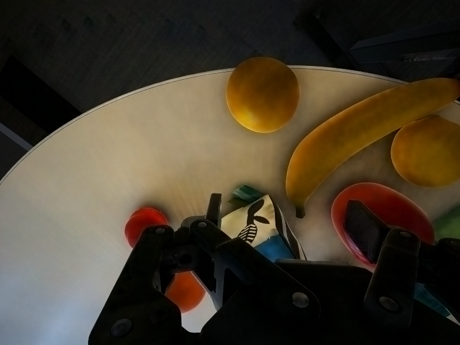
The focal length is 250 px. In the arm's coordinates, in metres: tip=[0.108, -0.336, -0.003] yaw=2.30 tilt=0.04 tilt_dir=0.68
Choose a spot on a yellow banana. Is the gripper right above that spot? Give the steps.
Yellow banana: at (339, 129)
Spot straight below the gripper: (266, 160)
Gap right in the image ~ 0.055 m
Gap up in the image ~ 0.042 m
Image right, in the arm's axes = (cos(yaw), sin(yaw)) = (cos(2.30), sin(2.30)) = (-0.666, 0.746)
Image up, in the arm's axes = (-sin(yaw), cos(yaw)) = (-0.746, -0.666)
Move = gap right * image right + gap up * image up = 0.055 * (-0.666, 0.746) + 0.042 * (-0.746, -0.666) = (-0.068, 0.013) m
Goal = tip + move = (0.108, -0.336) + (-0.068, 0.013) = (0.040, -0.323) m
Length of the move = sqrt((-0.068)**2 + 0.013**2) = 0.069 m
Lined up (within 0.02 m)? 0.069 >= 0.02, so no
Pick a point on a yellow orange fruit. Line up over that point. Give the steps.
Yellow orange fruit: at (269, 102)
Spot straight below the gripper: (266, 160)
Gap right in the image ~ -0.010 m
Gap up in the image ~ 0.065 m
Image right, in the arm's axes = (cos(yaw), sin(yaw)) = (cos(2.30), sin(2.30)) = (-0.666, 0.746)
Image up, in the arm's axes = (-sin(yaw), cos(yaw)) = (-0.746, -0.666)
Move = gap right * image right + gap up * image up = -0.010 * (-0.666, 0.746) + 0.065 * (-0.746, -0.666) = (-0.042, -0.051) m
Goal = tip + move = (0.108, -0.336) + (-0.042, -0.051) = (0.066, -0.387) m
Length of the move = sqrt((-0.042)**2 + (-0.051)**2) = 0.066 m
Already lined up (within 0.02 m)? 0.066 >= 0.02, so no
